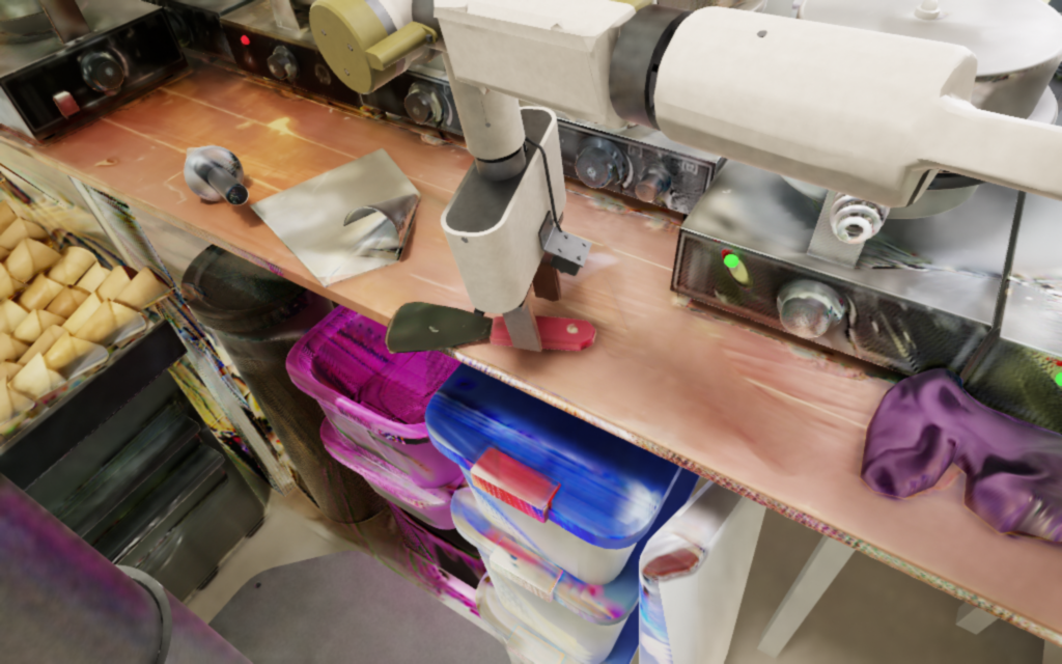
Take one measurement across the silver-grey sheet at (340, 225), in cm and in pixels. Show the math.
Real size ≈ 16.3 cm
Endpoints: (288, 248), (418, 192)
Apparent size = √((418 − 288)² + (248 − 192)²) = 142 px
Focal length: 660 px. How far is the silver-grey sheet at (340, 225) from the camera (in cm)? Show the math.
Depth = focal length × real size / apparent size = 660 × 16.3 / 142 = 75.8 cm
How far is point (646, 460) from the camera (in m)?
0.729
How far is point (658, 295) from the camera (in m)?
0.674
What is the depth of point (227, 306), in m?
1.087
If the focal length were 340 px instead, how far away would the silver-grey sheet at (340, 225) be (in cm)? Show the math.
Depth = focal length × real size / apparent size = 340 × 16.3 / 142 = 39.0 cm
